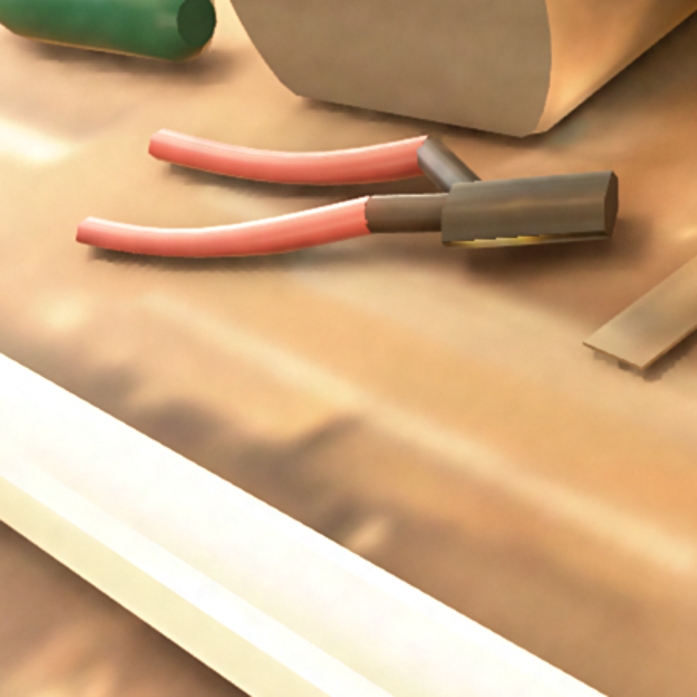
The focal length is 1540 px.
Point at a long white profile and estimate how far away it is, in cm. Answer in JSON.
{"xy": [424, 668], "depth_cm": 23.8}
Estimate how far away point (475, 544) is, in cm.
30.3
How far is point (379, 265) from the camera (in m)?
0.40
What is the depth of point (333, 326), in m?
0.38
